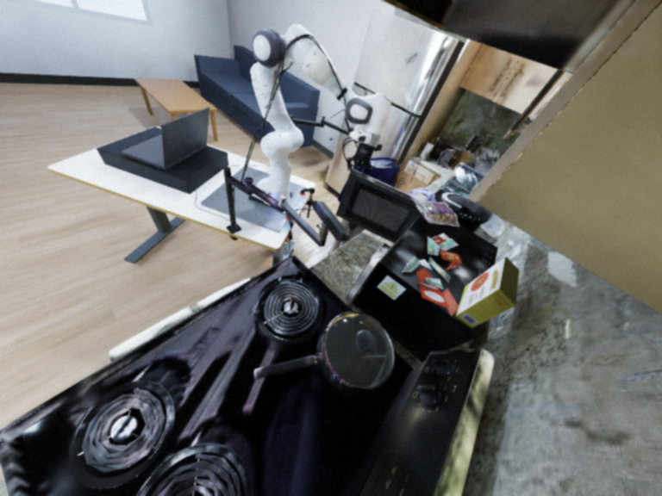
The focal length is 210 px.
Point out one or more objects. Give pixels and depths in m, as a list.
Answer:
- round cookware (361, 342): 0.540 m
- fridge freezer (390, 44): 1.727 m
- beige panel (590, 63): 0.246 m
- laptop (187, 143): 1.150 m

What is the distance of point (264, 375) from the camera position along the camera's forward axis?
50.5cm

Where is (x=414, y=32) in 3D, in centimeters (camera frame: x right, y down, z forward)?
(62.5, -162.4, 159.9)

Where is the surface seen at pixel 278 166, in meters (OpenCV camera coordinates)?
(-0.261, -0.407, 1.064)

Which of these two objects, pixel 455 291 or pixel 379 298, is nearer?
pixel 455 291

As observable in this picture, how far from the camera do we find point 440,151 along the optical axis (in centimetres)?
209.2

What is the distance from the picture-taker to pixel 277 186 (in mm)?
1158

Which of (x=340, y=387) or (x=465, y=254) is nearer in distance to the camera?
(x=340, y=387)

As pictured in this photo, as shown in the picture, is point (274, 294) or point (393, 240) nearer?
point (274, 294)

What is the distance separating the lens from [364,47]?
73.80 inches

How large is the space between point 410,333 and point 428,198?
1208mm

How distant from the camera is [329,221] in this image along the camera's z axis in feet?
2.036

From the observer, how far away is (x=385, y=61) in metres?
1.804

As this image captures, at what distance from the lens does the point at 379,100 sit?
819mm

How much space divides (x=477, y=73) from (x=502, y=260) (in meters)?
2.014

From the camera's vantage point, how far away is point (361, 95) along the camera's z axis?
6.765 ft

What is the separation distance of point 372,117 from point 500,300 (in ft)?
2.532

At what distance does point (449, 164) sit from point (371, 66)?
1.155 metres
